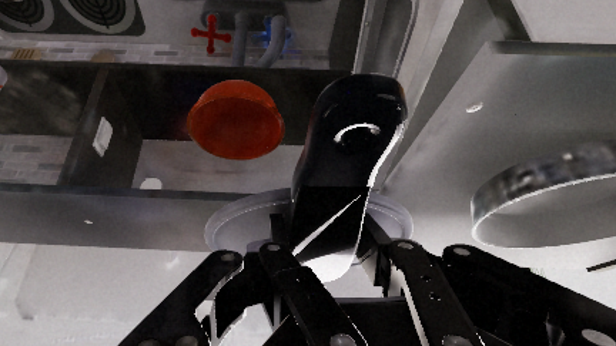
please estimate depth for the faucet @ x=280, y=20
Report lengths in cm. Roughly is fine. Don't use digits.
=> Forty-two centimetres.
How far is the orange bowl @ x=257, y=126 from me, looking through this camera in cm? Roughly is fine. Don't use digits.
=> Forty centimetres.
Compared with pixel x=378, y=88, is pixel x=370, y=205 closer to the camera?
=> No.
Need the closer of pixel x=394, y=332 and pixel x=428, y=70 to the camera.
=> Pixel x=394, y=332.
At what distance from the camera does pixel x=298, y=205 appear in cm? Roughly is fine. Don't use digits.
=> Fourteen centimetres.
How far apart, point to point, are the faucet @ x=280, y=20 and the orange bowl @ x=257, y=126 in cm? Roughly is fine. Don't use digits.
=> Thirteen centimetres.
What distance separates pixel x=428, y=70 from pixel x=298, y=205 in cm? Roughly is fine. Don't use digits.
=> Eleven centimetres.
